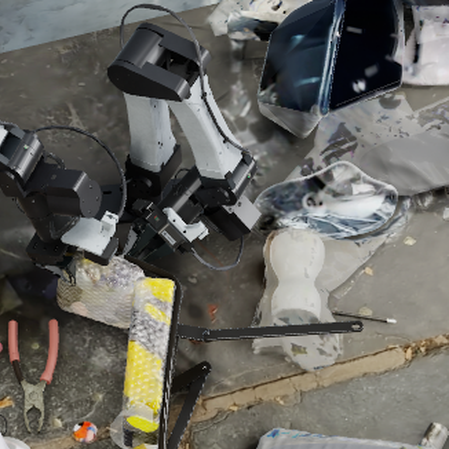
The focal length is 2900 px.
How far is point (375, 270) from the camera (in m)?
4.508
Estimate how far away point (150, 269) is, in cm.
436.9
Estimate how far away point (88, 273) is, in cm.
436.2
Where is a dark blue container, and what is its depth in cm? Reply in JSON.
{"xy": [296, 87], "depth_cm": 448.8}
